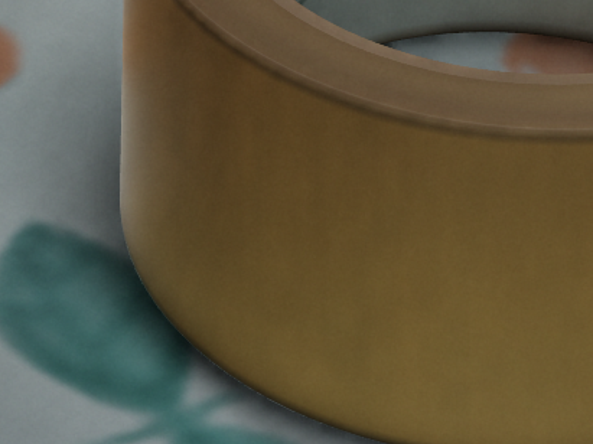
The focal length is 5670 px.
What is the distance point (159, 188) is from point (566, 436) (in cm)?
5.8

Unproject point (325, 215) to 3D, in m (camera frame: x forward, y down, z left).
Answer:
(0.658, -0.001, -0.003)

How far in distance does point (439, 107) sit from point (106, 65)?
98 mm

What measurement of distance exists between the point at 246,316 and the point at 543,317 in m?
0.04

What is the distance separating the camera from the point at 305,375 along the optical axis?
2.213ft

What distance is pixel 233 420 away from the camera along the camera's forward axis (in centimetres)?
67.8

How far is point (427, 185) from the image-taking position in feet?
2.13

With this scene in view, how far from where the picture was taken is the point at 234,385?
684 millimetres

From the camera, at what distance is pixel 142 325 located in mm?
692

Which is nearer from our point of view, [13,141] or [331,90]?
[331,90]

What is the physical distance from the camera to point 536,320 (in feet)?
2.17

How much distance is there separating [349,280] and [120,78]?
80 mm

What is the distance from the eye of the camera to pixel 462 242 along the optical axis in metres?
0.65

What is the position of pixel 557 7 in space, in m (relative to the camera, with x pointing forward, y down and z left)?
(0.739, -0.028, -0.034)

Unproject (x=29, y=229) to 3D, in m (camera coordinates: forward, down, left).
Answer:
(0.706, 0.001, 0.033)

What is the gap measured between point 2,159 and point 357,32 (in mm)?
52

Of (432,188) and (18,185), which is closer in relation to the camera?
(432,188)

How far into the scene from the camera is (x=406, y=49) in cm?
73.9

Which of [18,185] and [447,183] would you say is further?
[18,185]

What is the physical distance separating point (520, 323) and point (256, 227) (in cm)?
3.3

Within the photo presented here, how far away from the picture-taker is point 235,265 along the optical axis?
673mm
